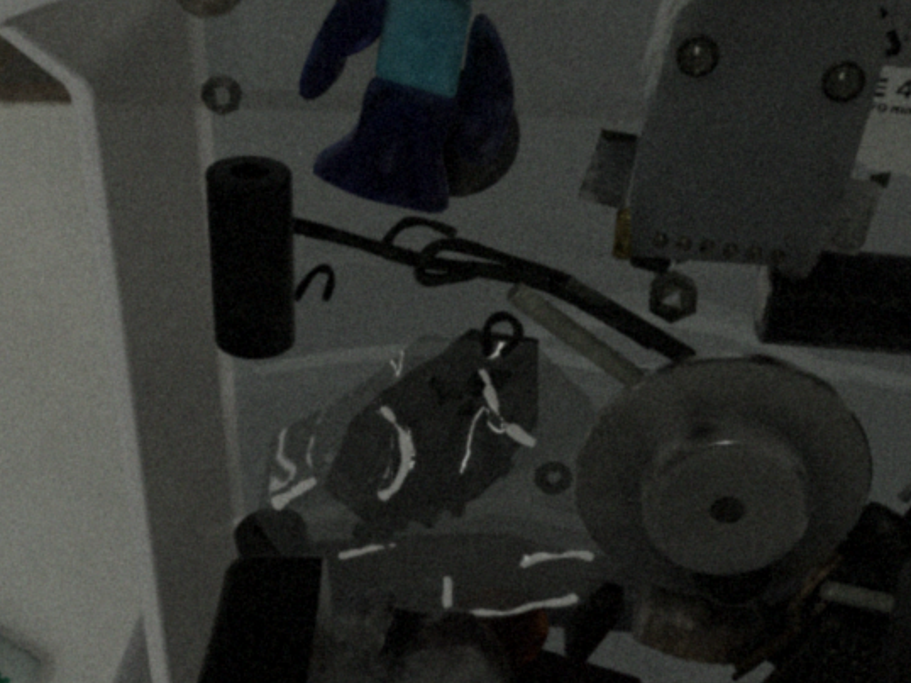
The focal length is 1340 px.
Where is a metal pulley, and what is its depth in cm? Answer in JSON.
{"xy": [651, 483], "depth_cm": 19.5}
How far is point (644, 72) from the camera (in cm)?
17.6
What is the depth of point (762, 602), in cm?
22.1
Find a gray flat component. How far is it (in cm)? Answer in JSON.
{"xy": [766, 178], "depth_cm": 17.2}
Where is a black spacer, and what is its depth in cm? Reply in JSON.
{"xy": [265, 217], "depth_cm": 18.4}
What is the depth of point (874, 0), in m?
0.16
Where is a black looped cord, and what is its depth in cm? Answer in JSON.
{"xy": [517, 273], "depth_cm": 19.3}
